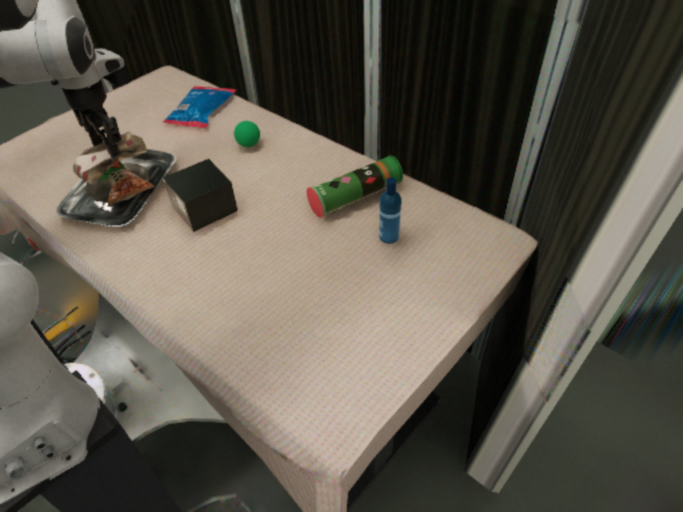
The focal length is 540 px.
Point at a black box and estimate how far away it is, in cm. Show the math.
Location: (199, 183)
Edges: (190, 166), (213, 222)
Apparent span = √((213 - 190)² + (222 - 166)²) = 61 px
True span ≈ 13.0 cm
Depth = focal length × true span / apparent span = 540 × 13.0 / 61 = 115.1 cm
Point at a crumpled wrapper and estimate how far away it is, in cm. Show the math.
Location: (132, 144)
Edges: (76, 174), (138, 137)
Apparent span = √((138 - 76)² + (174 - 137)²) = 72 px
True span ≈ 15.6 cm
Depth = focal length × true span / apparent span = 540 × 15.6 / 72 = 117.0 cm
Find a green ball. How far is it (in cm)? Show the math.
Location: (251, 134)
Edges: (233, 133), (260, 133)
Apparent span = 260 - 233 = 27 px
True span ≈ 6.3 cm
Depth = focal length × true span / apparent span = 540 × 6.3 / 27 = 126.0 cm
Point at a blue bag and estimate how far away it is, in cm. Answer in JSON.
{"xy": [187, 114], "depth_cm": 142.3}
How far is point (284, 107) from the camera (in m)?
1.695
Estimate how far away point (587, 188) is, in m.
0.838
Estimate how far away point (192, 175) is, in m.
1.147
